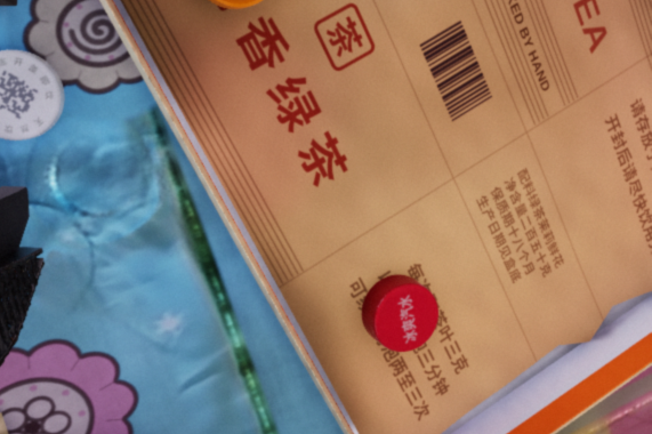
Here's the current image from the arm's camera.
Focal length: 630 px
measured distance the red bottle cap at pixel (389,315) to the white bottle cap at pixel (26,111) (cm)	16
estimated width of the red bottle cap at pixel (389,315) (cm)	3
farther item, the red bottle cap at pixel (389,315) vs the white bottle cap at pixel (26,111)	red bottle cap
